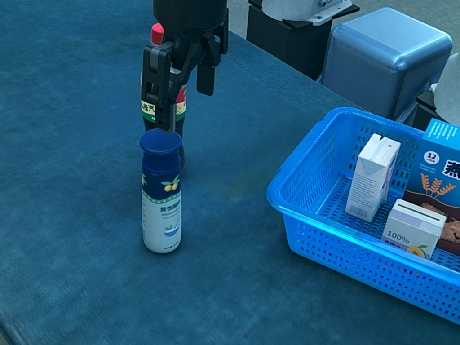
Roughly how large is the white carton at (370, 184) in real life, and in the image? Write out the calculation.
True size ≈ 12.2 cm
Edge pixels: (362, 219), (383, 136)
Size in the image = sqrt((383 - 362)^2 + (219 - 136)^2) = 86 px
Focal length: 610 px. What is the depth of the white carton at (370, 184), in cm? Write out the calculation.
Distance = focal length * true size / size in the image = 610 * 12.2 / 86 = 86.5 cm
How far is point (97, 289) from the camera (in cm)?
75.9
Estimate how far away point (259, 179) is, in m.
0.94
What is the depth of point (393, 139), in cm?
90.0
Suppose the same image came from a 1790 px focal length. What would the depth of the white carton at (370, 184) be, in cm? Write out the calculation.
Distance = focal length * true size / size in the image = 1790 * 12.2 / 86 = 253.9 cm
